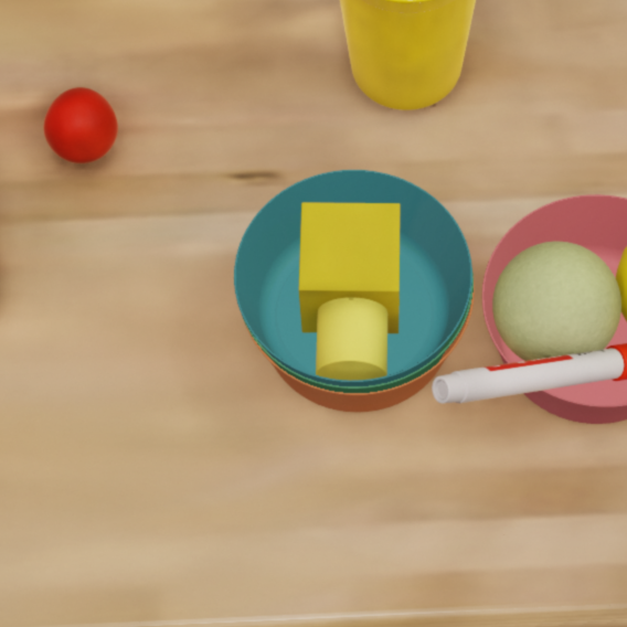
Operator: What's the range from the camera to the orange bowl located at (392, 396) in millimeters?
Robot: Around 1083 millimeters.
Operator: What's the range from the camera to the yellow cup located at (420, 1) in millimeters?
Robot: Around 1070 millimeters.
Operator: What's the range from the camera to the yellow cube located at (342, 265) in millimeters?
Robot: Around 1069 millimeters.
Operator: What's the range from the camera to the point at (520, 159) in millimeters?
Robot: Around 1174 millimeters.
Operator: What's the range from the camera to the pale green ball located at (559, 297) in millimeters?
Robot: Around 1060 millimeters.
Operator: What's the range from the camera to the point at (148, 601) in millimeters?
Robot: Around 1070 millimeters.
